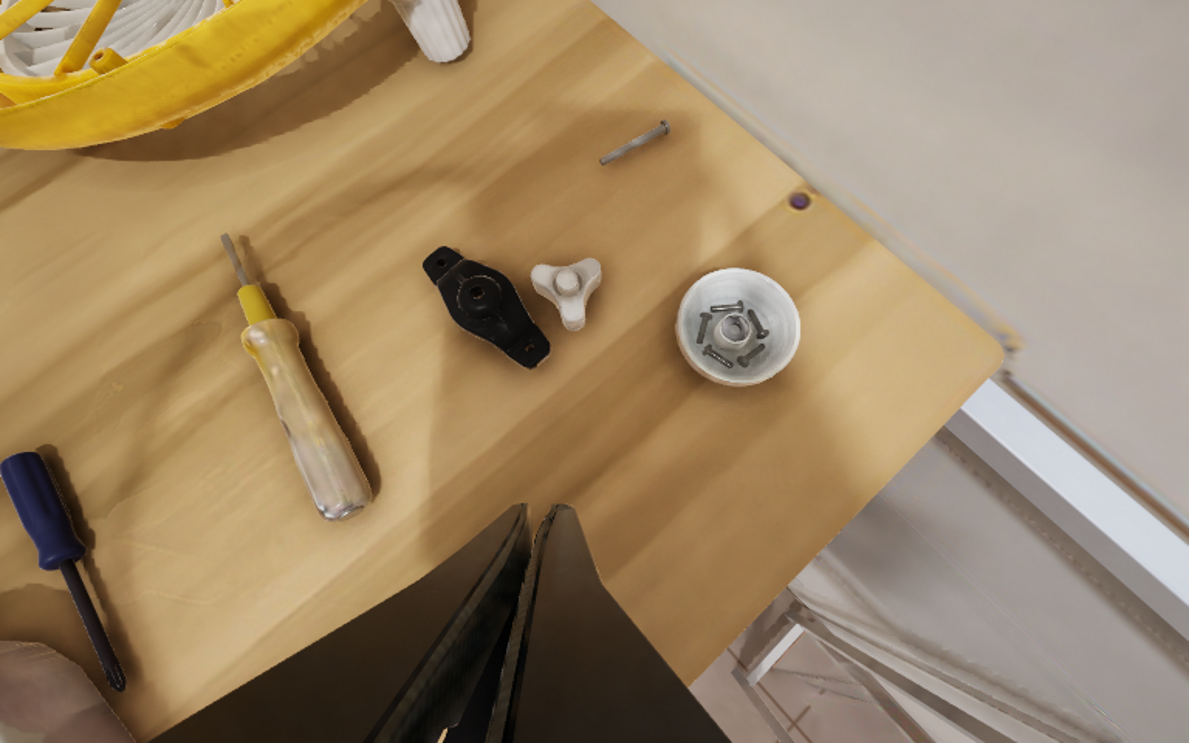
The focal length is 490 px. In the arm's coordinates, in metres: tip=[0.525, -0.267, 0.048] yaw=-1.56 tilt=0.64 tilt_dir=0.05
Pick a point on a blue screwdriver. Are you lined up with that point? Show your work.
Blue screwdriver: pixel (30, 500)
Going straight down, the gripper lands at: (567, 522)
Gap right in the image ~ -0.168 m
Gap up in the image ~ 0.006 m
Image right, in the arm's axes = (cos(yaw), sin(yaw)) = (cos(-1.56), sin(-1.56)) = (0.011, -1.000)
Image up, in the arm's axes = (-sin(yaw), cos(yaw)) = (1.000, 0.011)
Move = gap right * image right + gap up * image up = -0.168 * (0.011, -1.000) + 0.006 * (1.000, 0.011) = (0.004, 0.168) m
Goal = tip + move = (0.525, -0.267) + (0.004, 0.168) = (0.529, -0.099) m
Distance to move = sqrt(0.004**2 + 0.168**2) = 0.168 m
Lined up (within 0.02 m)? 0.168 >= 0.02, so no
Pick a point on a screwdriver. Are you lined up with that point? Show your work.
Screwdriver: pixel (321, 445)
Going straight down, the gripper lands at: (567, 522)
Gap right in the image ~ -0.075 m
Gap up in the image ~ 0.023 m
Image right, in the arm's axes = (cos(yaw), sin(yaw)) = (cos(-1.56), sin(-1.56)) = (0.011, -1.000)
Image up, in the arm's axes = (-sin(yaw), cos(yaw)) = (1.000, 0.011)
Move = gap right * image right + gap up * image up = -0.075 * (0.011, -1.000) + 0.023 * (1.000, 0.011) = (0.022, 0.075) m
Goal = tip + move = (0.525, -0.267) + (0.022, 0.075) = (0.547, -0.192) m
Distance to move = sqrt(0.022**2 + 0.075**2) = 0.078 m
Lined up (within 0.02 m)? 0.078 >= 0.02, so no
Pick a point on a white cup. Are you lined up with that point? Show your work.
White cup: pixel (784, 316)
Going straight down, the gripper lands at: (567, 522)
Gap right in the image ~ 0.072 m
Gap up in the image ~ 0.065 m
Image right, in the arm's axes = (cos(yaw), sin(yaw)) = (cos(-1.56), sin(-1.56)) = (0.011, -1.000)
Image up, in the arm's axes = (-sin(yaw), cos(yaw)) = (1.000, 0.011)
Move = gap right * image right + gap up * image up = 0.072 * (0.011, -1.000) + 0.065 * (1.000, 0.011) = (0.066, -0.071) m
Goal = tip + move = (0.525, -0.267) + (0.066, -0.071) = (0.591, -0.338) m
Distance to move = sqrt(0.066**2 + (-0.071)**2) = 0.097 m
Lined up (within 0.02 m)? 0.097 >= 0.02, so no
